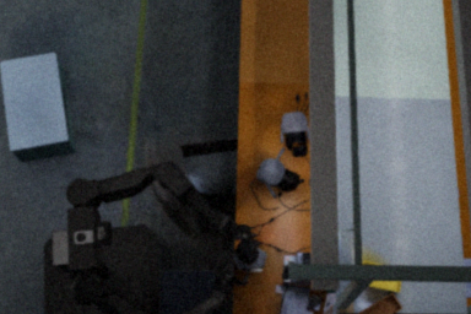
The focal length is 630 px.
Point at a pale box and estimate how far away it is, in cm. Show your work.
Position in the image: (42, 108)
Opposite edges: (29, 56), (44, 158)
Span in pixels = sqrt((44 - 29)^2 + (158 - 56)^2) = 103 px
Real span: about 62.4 cm
Distance = focal length * real span / span in pixels = 630 * 62.4 / 103 = 381.7 cm
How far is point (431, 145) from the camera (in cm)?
266.7
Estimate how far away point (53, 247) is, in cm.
266.8
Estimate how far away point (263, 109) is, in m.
3.165
